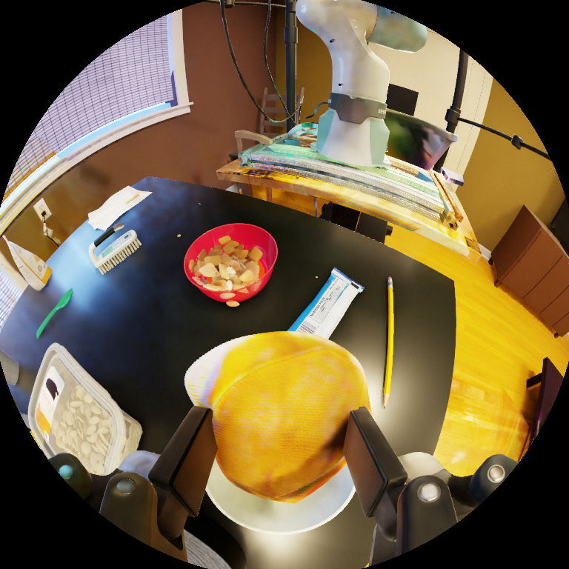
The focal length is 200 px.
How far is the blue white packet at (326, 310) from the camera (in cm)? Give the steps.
Physical size ≈ 4.2 cm
Endpoints: (312, 299), (340, 320)
Apparent size = sqrt((340 - 312)^2 + (320 - 299)^2) = 35 px
Depth = focal length * physical size / apparent size = 200 * 4.2 / 35 = 24.0 cm
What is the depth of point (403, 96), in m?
0.54
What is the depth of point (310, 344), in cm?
6.2
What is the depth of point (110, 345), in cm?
20.3
